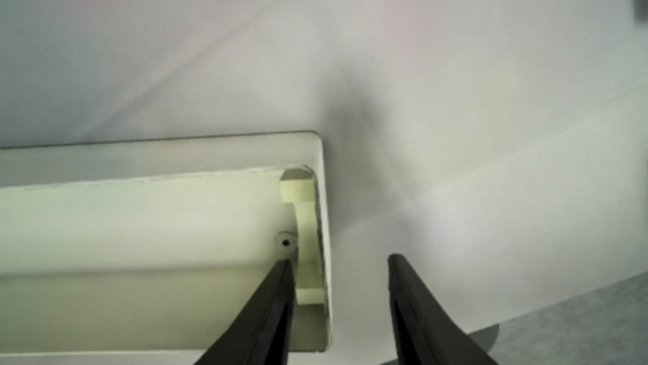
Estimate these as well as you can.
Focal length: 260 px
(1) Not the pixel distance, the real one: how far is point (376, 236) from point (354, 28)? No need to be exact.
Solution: 12 cm
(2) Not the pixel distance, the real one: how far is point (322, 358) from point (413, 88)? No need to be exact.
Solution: 22 cm
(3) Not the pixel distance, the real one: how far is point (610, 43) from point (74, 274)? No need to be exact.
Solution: 33 cm
